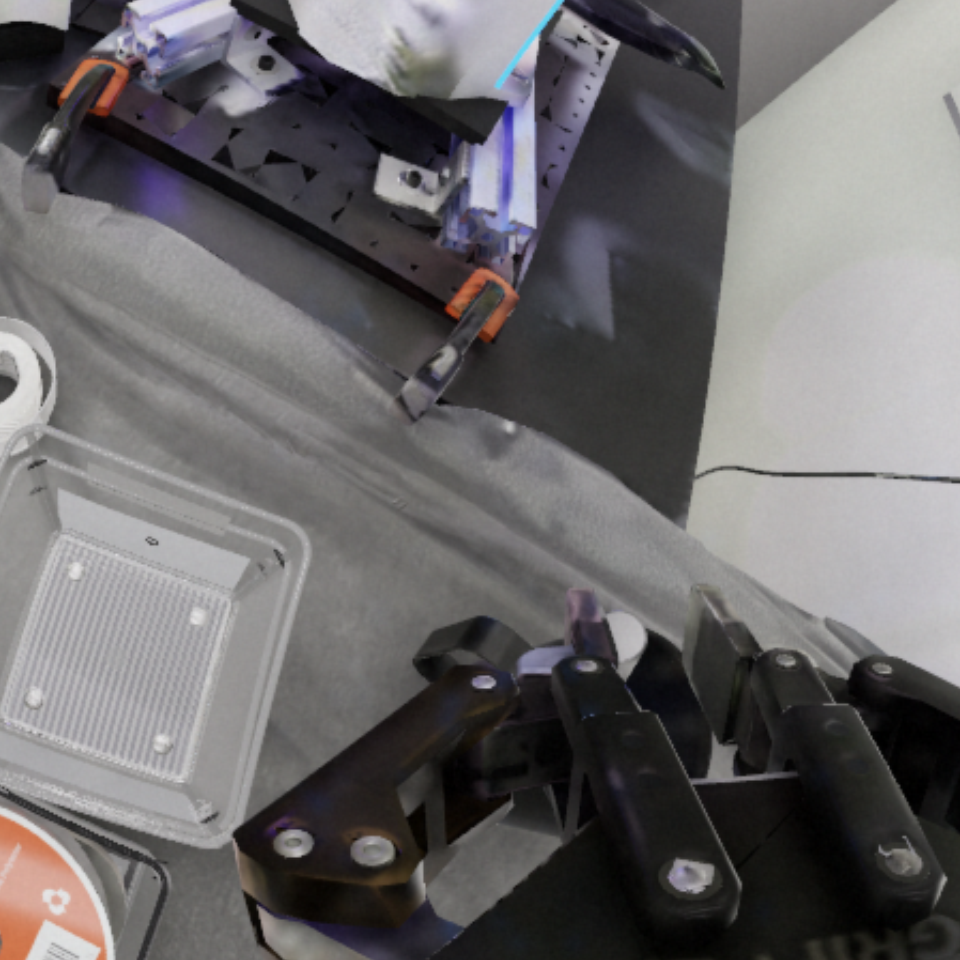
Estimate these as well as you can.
L/R of the empty clear container at pixel (116, 627) w.r.t. gripper = left
Image-frame vertical shift to point the fingers at the empty clear container at pixel (116, 627) = down
the empty clear container at pixel (116, 627) z-depth (metres) = 0.24
